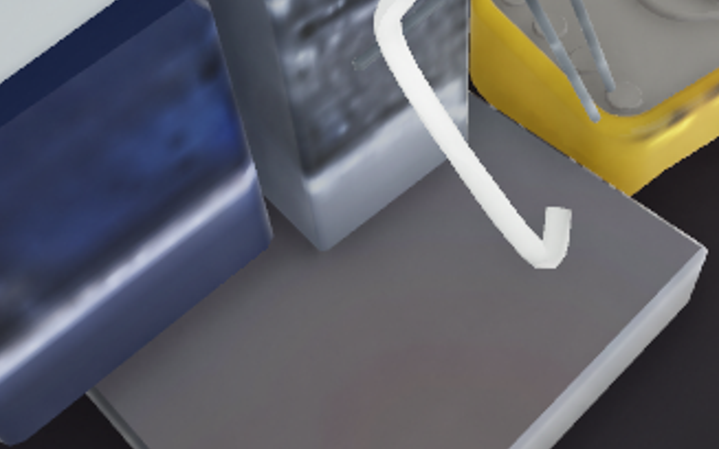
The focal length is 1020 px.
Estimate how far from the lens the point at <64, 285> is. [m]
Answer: 0.245 m
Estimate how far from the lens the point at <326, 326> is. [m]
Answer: 0.293 m
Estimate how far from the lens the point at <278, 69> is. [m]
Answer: 0.237 m
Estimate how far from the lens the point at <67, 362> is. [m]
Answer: 0.266 m
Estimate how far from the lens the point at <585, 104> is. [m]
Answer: 0.298 m
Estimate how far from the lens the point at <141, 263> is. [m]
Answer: 0.262 m
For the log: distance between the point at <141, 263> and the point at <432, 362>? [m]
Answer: 0.084 m
